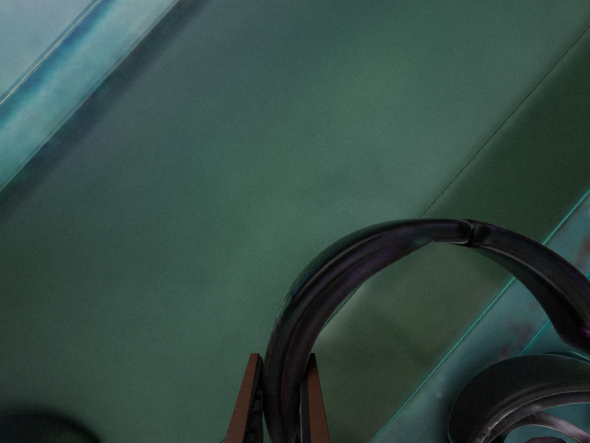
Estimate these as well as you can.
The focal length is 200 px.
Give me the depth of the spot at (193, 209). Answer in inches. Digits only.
6.8

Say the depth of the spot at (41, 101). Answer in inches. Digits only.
6.1

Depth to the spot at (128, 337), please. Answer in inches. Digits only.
6.7

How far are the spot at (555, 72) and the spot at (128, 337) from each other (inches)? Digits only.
18.0

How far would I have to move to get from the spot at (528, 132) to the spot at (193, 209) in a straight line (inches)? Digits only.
12.4

